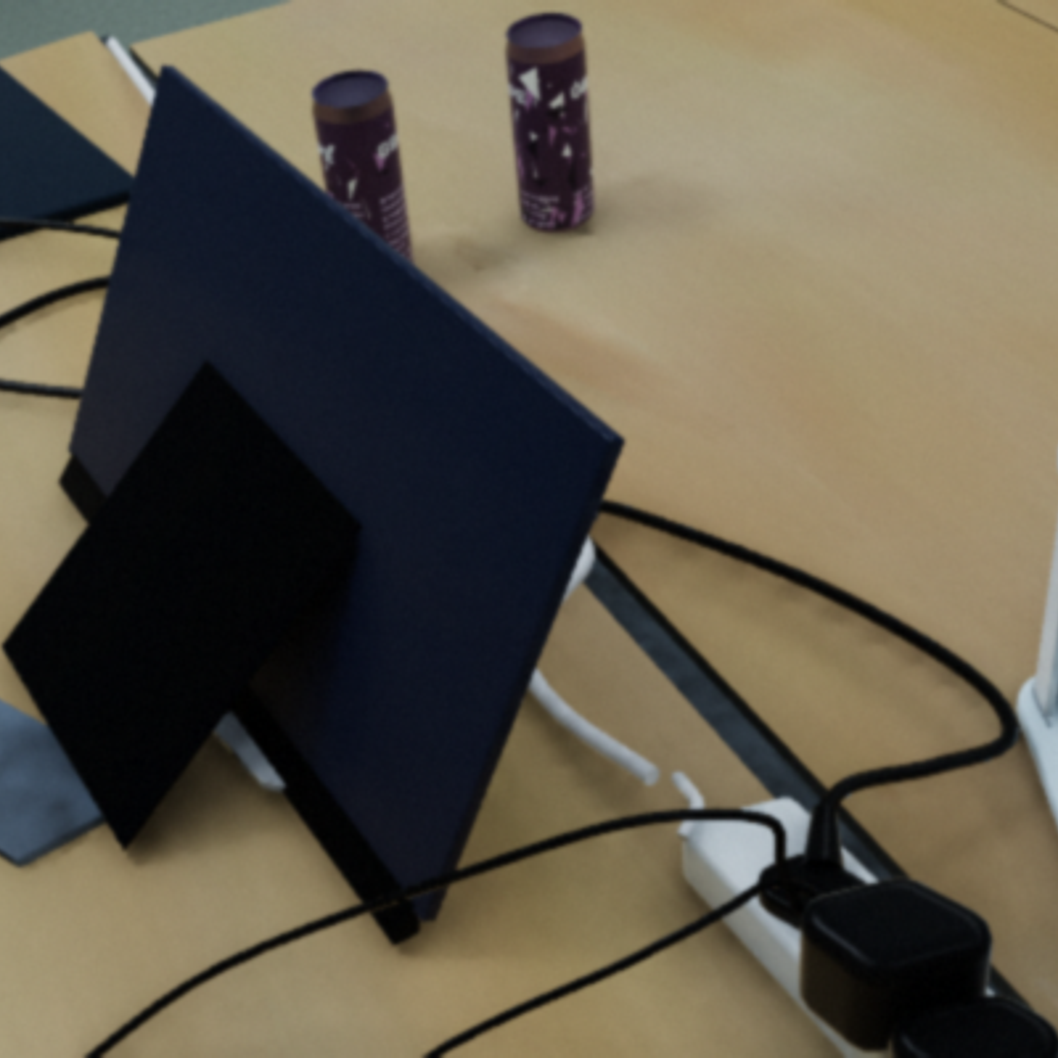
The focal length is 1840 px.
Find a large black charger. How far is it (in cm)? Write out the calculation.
Pixel: (905, 927)
Endpoints: (798, 965), (988, 965)
Size in the image = 988 - 798 = 190 px
Physical size ≈ 6.5 cm
Distance = focal length · physical size / size in the image = 1840 · 6.5 / 190 = 62.9 cm
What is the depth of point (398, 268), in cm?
77.7
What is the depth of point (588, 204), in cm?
118.3
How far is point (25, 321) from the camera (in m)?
1.208
